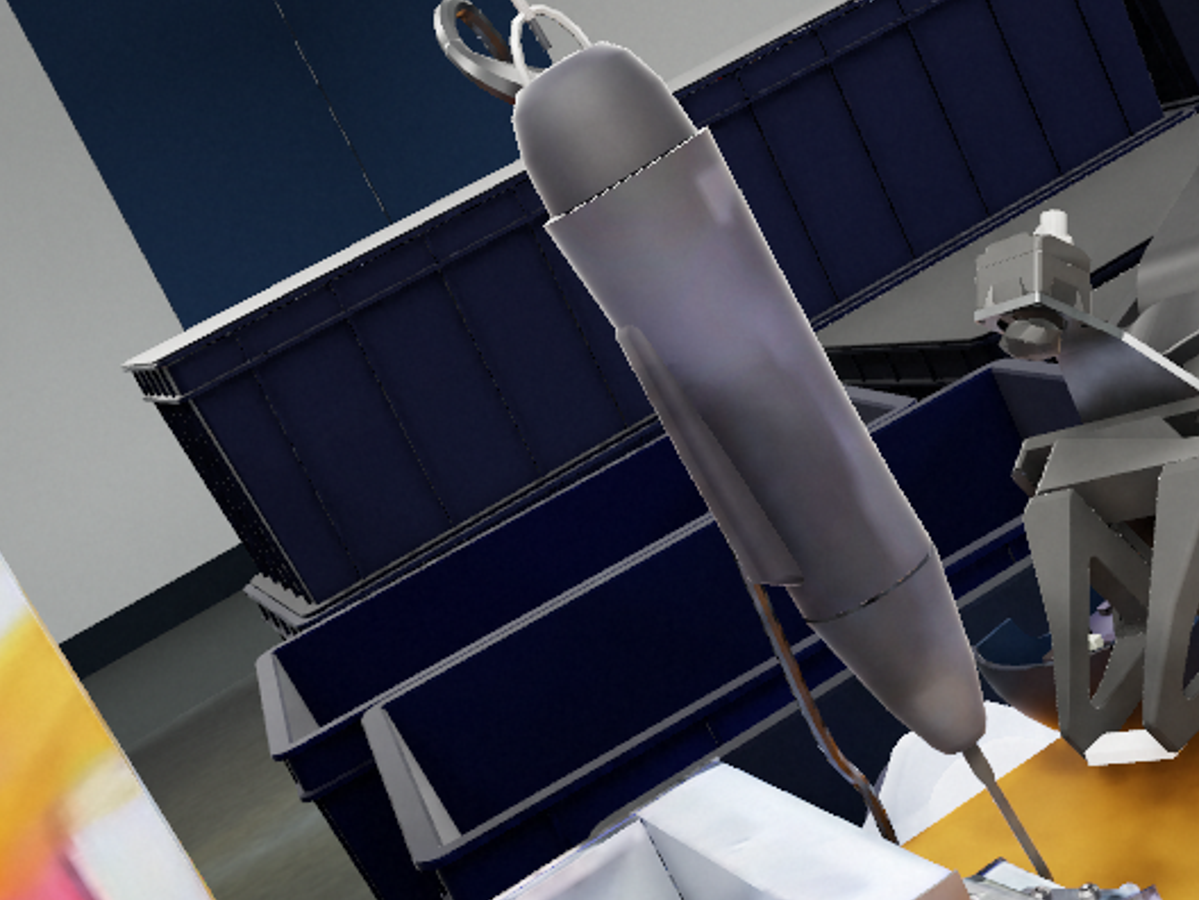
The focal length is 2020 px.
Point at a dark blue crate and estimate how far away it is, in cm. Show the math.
Position in the image: (303, 464)
Endpoints: (327, 275), (468, 527)
Size in pixels = √((468 - 327)² + (527 - 275)²) = 289 px
Physical size ≈ 32.9 cm
Depth = focal length · physical size / size in pixels = 2020 · 32.9 / 289 = 230.0 cm
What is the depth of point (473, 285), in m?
2.295
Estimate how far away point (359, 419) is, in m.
2.254
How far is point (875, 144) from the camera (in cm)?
249.5
